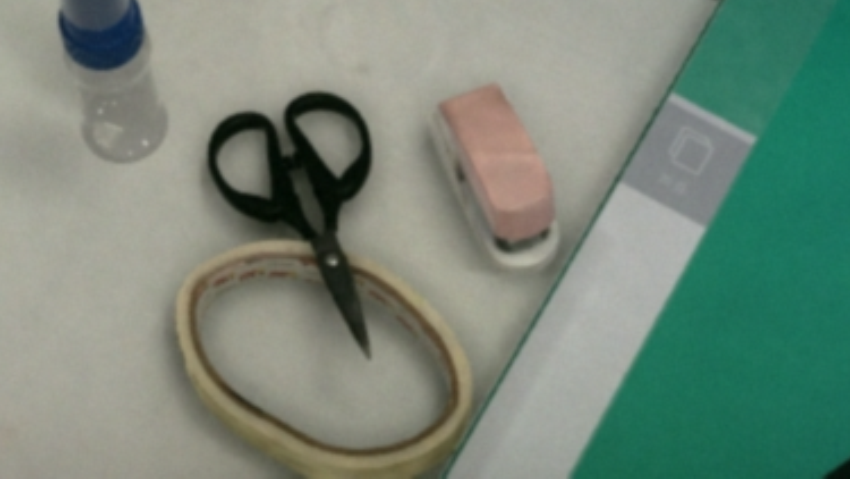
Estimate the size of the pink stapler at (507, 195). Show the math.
True span ≈ 6.8 cm
Edges: (461, 95), (541, 269)
Apparent span = √((541 - 461)² + (269 - 95)²) = 192 px
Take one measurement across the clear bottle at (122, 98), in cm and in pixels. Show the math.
True span ≈ 2.8 cm
Edges: (81, 109), (157, 90)
Apparent span = √((157 - 81)² + (109 - 90)²) = 78 px
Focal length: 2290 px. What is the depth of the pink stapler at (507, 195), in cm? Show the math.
Depth = focal length × true span / apparent span = 2290 × 6.8 / 192 = 81.1 cm
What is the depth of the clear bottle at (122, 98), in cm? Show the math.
Depth = focal length × true span / apparent span = 2290 × 2.8 / 78 = 82.2 cm
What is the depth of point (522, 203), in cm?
78.6
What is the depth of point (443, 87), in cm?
84.9
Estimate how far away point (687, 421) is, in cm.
76.5
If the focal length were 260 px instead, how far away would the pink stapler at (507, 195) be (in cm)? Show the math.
Depth = focal length × true span / apparent span = 260 × 6.8 / 192 = 9.2 cm
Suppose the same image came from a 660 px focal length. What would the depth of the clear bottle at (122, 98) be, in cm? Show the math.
Depth = focal length × true span / apparent span = 660 × 2.8 / 78 = 23.7 cm
